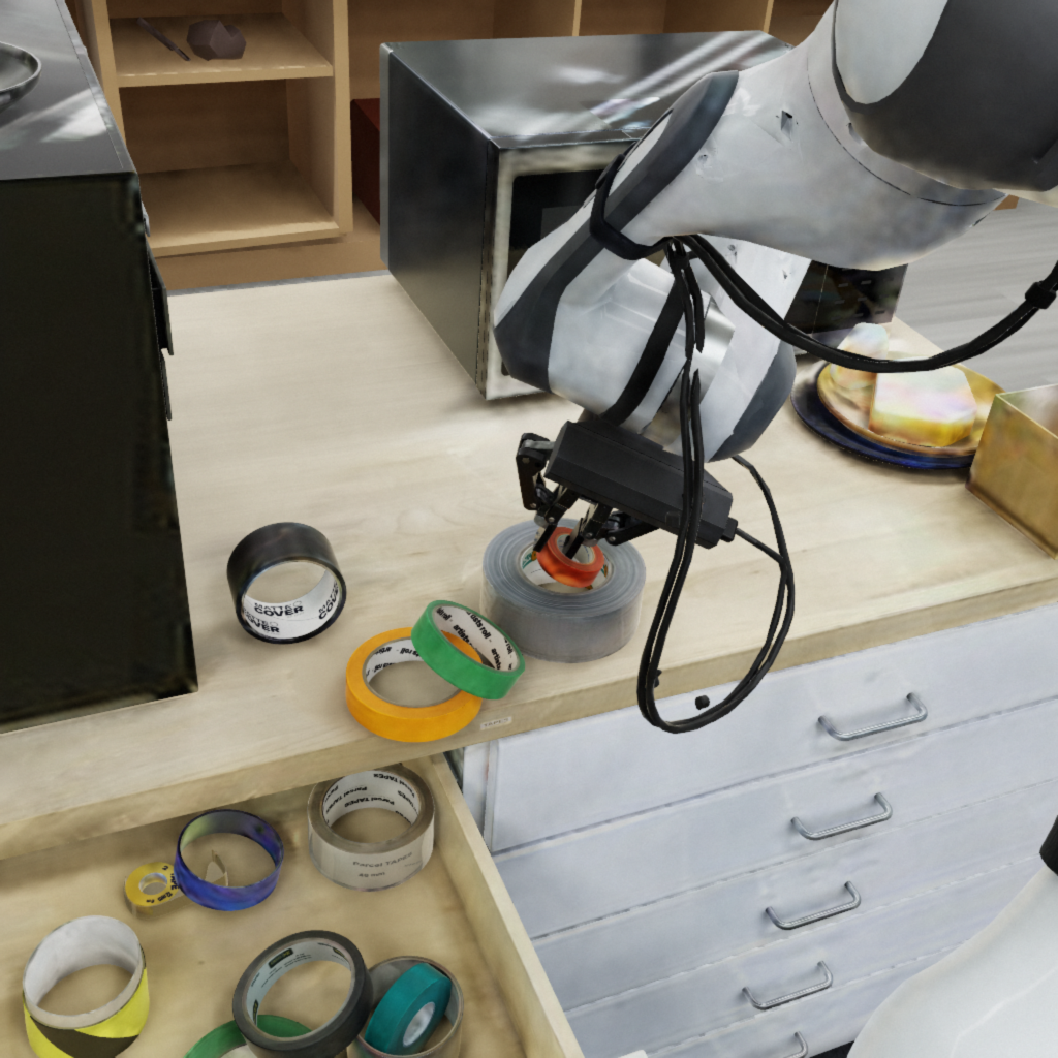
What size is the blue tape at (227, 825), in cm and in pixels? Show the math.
Actual span ≈ 8.2 cm
Endpoints: (176, 851), (280, 869)
Apparent span = √((280 − 176)² + (869 − 851)²) = 106 px
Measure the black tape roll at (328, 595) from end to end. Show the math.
Actual span ≈ 10.0 cm
Endpoints: (272, 523), (301, 641)
Apparent span = √((301 − 272)² + (641 − 523)²) = 122 px
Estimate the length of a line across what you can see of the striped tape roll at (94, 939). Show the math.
Actual span ≈ 8.3 cm
Endpoints: (22, 986), (147, 986)
Apparent span = 147 − 22 = 125 px
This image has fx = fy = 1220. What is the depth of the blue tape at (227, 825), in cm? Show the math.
Distance = focal length × actual span ÷ apparent span = 1220 × 8.2 ÷ 106 = 94.4 cm
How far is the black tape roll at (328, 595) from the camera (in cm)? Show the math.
Distance = focal length × actual span ÷ apparent span = 1220 × 10.0 ÷ 122 = 100.0 cm
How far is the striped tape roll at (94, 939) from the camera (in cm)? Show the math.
Distance = focal length × actual span ÷ apparent span = 1220 × 8.3 ÷ 125 = 81.0 cm
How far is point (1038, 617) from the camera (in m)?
1.174
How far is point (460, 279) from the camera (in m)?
1.309
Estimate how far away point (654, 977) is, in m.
1.281
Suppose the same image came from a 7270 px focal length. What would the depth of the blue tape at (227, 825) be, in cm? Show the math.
Distance = focal length × actual span ÷ apparent span = 7270 × 8.2 ÷ 106 = 562.4 cm
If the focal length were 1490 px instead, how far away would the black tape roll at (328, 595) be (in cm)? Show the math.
Distance = focal length × actual span ÷ apparent span = 1490 × 10.0 ÷ 122 = 122.1 cm
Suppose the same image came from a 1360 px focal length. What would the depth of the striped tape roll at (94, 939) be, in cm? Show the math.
Distance = focal length × actual span ÷ apparent span = 1360 × 8.3 ÷ 125 = 90.3 cm
